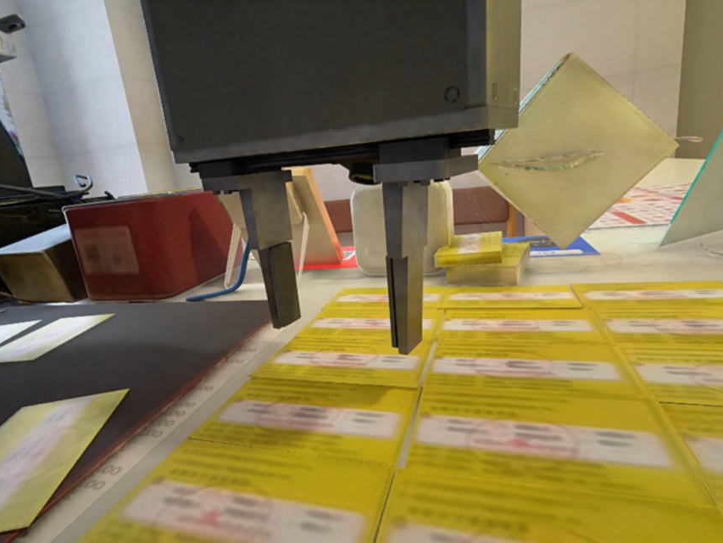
Between the yellow coupon at <662, 325> and the spot at pixel <503, 88>, the lens is nearest to the spot at pixel <503, 88>.
The image puts the spot at pixel <251, 540> at a depth of twelve centimetres.
The camera is separated from the spot at pixel <321, 363> by twenty-three centimetres.
The depth at the spot at pixel <562, 439> is fifteen centimetres.
Along the camera's viewing axis, the spot at pixel <161, 265> is thirty-nine centimetres out.
From where the picture was taken, the spot at pixel <399, 298> is about seventeen centimetres away.
